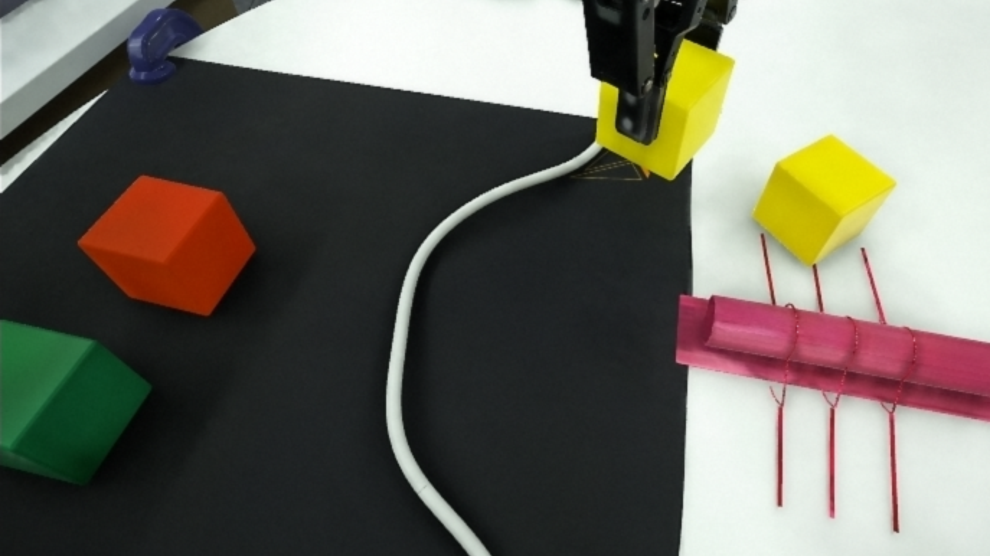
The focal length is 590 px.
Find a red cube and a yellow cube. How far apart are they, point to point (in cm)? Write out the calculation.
Red cube: at (202, 242), depth: about 30.4 cm
Yellow cube: at (813, 206), depth: about 33.5 cm
Offset in the image plane: about 33.0 cm
Depth offset = 33.5 - 30.4 = 3.1 cm
Total distance = sqrt(offset in the image plane^2 + depth offset^2) = sqrt(33.0^2 + 3.1^2) = 33.1 cm
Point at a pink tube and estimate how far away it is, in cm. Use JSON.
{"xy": [946, 368], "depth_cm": 29.3}
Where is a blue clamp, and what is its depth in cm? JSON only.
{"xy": [152, 71], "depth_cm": 43.8}
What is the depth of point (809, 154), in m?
0.349
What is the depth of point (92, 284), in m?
0.333
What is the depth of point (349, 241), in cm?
35.8
